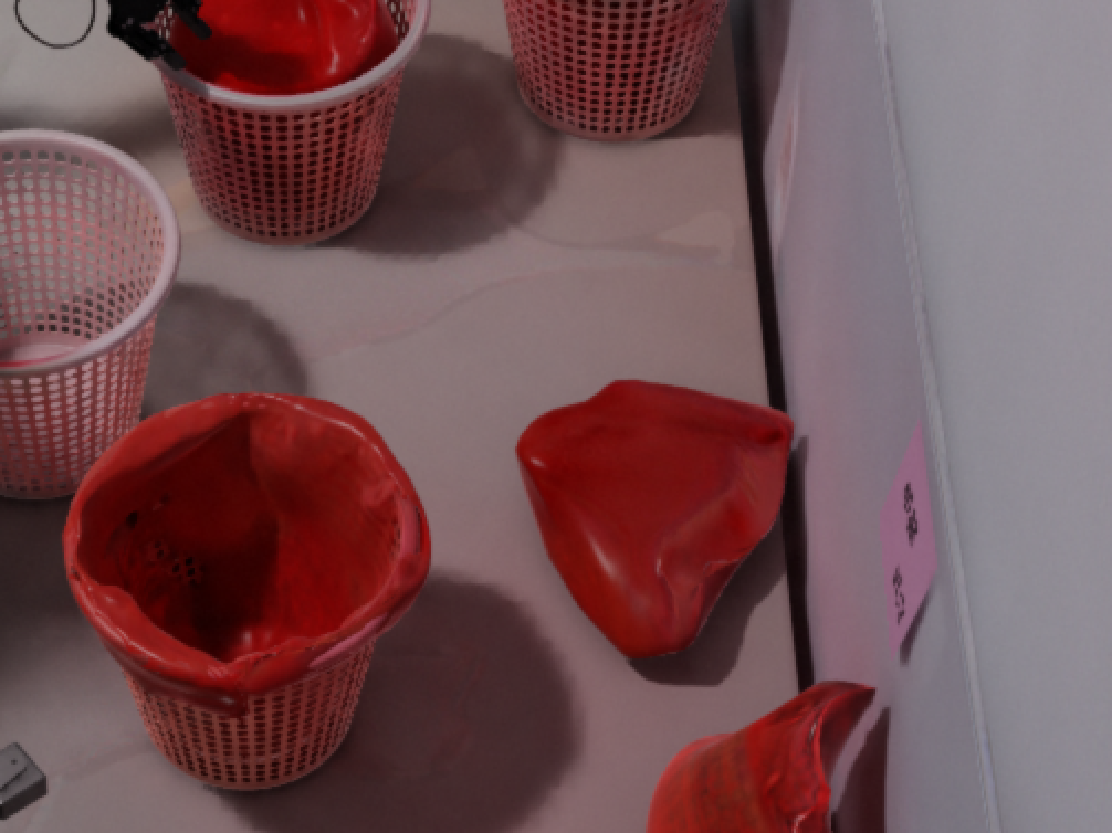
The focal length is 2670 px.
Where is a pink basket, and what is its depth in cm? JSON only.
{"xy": [642, 129], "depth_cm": 286.0}
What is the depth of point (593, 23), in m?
2.714
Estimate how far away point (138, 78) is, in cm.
295.7
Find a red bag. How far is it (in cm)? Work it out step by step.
Position in the image: (657, 476)
Edge pixels: (524, 491), (755, 545)
Apparent span = √((755 − 524)² + (545 − 491)²) = 237 px
Real span ≈ 22.0 cm
Distance from the camera = focal length × real span ÷ apparent span = 2670 × 22.0 ÷ 237 = 247.8 cm
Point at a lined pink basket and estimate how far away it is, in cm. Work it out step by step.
Position in the image: (239, 580)
Edge pixels: (172, 409), (347, 731)
Apparent span = √((347 − 172)² + (731 − 409)²) = 366 px
Real span ≈ 32.6 cm
Distance from the camera = focal length × real span ÷ apparent span = 2670 × 32.6 ÷ 366 = 237.8 cm
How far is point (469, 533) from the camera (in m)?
2.568
